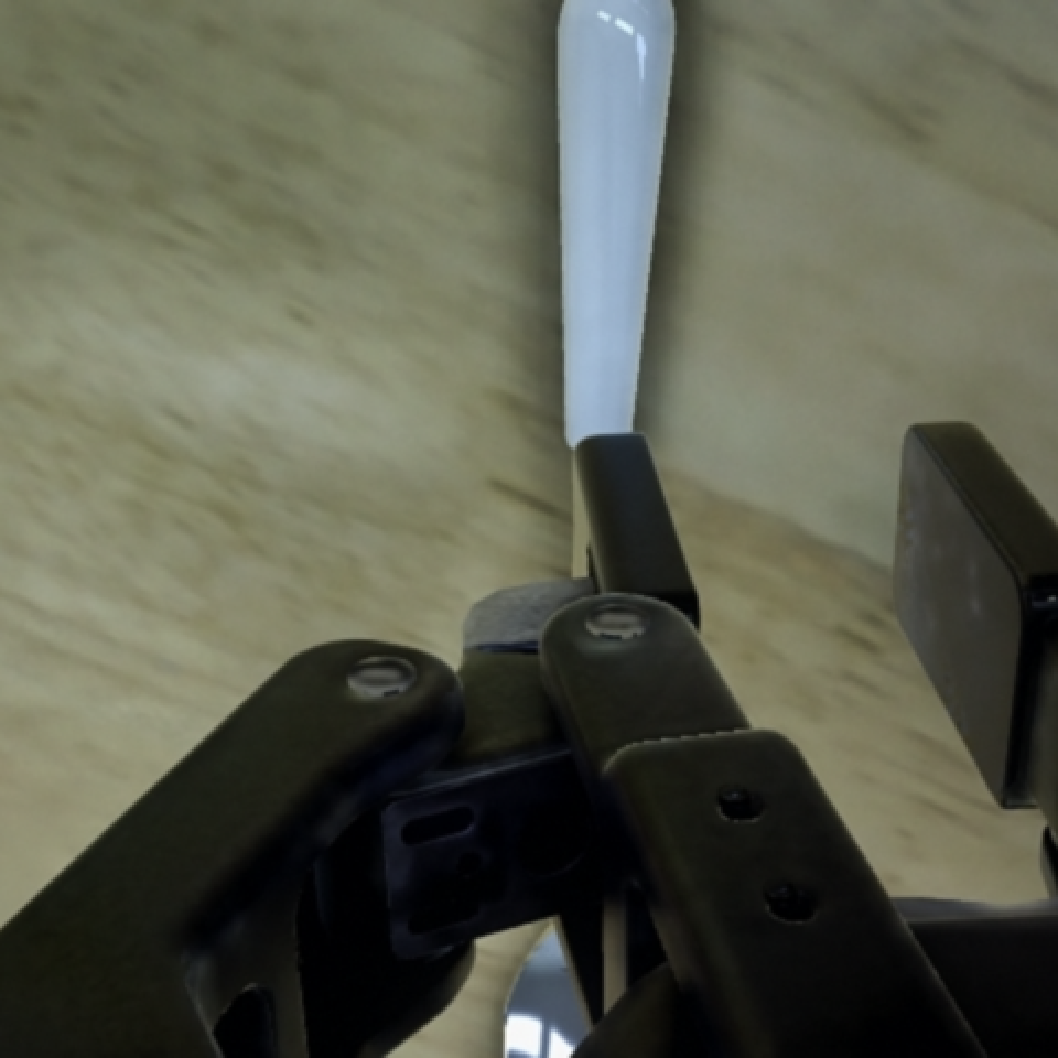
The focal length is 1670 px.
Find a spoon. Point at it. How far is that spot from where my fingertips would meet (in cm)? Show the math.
Where the fingertips would meet: pixel (769, 513), depth ≈ 17.0 cm
Spoon: pixel (618, 195), depth ≈ 19.9 cm
Ahead = object depth - fingertip depth = 19.9 - 17.0 = 2.9 cm
Right of the fingertips ≈ -1.2 cm
Down from the fingertips ≈ -3.8 cm
Distance = √(ahead² + right² + down²) = √(2.9² + (-1.2)² + (-3.8)²) = 4.9 cm
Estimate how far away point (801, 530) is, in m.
0.231
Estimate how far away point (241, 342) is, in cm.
21.9
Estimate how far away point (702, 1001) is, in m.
0.085
